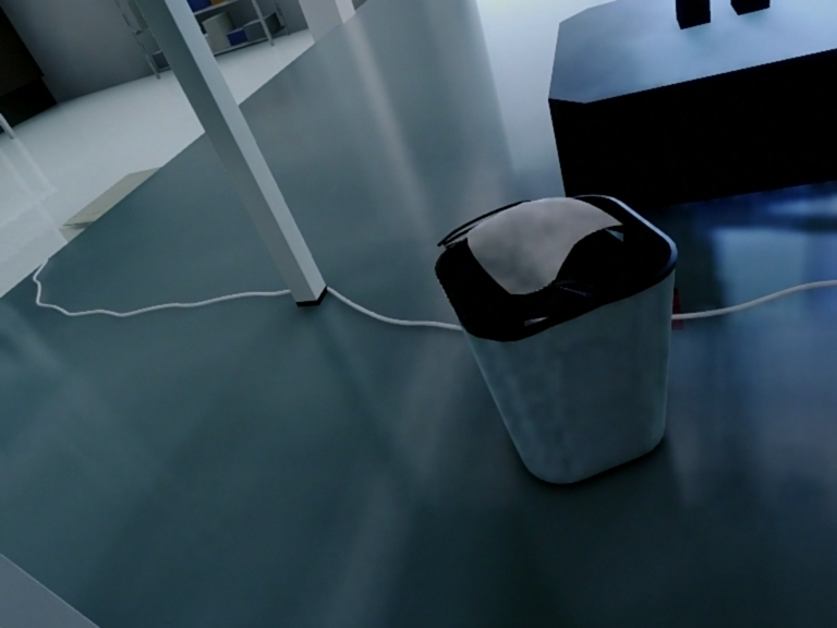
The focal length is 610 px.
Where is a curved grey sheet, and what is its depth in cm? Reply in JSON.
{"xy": [511, 237], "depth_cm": 66.3}
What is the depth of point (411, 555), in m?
0.709
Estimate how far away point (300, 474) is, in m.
0.866
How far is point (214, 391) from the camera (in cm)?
109.3
